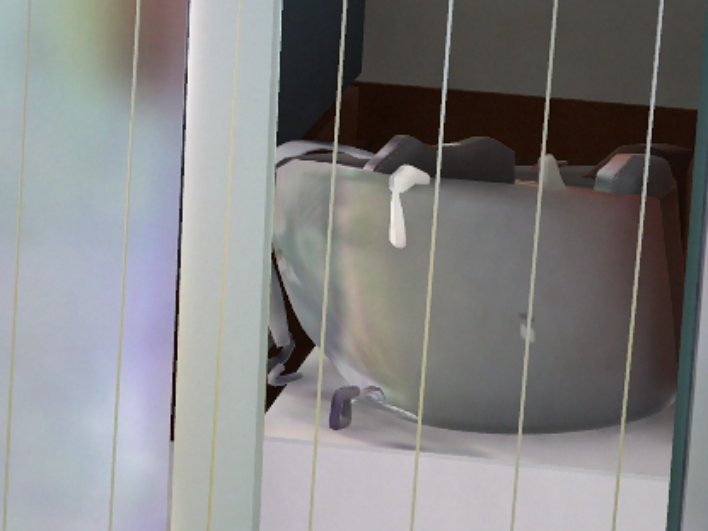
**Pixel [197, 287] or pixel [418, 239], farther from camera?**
pixel [418, 239]

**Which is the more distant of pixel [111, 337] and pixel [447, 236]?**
pixel [447, 236]

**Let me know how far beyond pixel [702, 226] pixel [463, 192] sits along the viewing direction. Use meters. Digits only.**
0.42

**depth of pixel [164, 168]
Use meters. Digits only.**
2.11

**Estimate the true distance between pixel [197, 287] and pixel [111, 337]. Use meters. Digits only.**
0.06

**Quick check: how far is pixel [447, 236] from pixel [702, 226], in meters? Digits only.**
0.43

